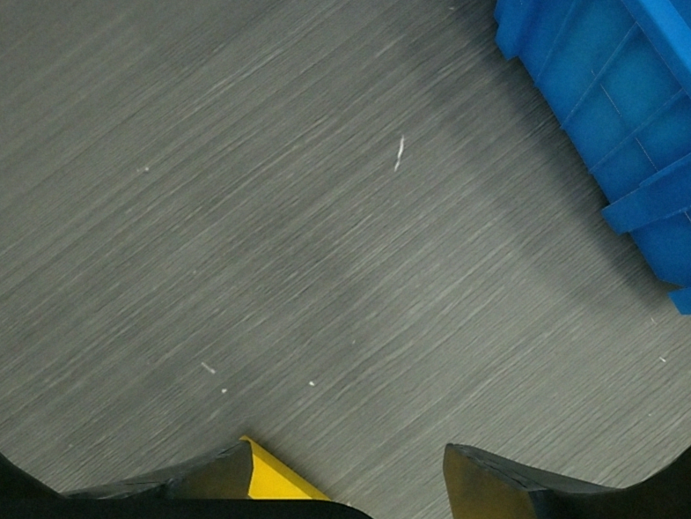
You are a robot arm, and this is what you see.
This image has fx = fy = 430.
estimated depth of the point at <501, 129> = 11.1 in.
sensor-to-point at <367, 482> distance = 10.0 in.
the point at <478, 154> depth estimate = 11.0 in.
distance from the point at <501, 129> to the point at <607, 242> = 3.9 in.
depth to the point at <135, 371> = 11.1 in.
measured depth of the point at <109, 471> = 10.7 in.
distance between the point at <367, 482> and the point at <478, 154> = 8.5 in.
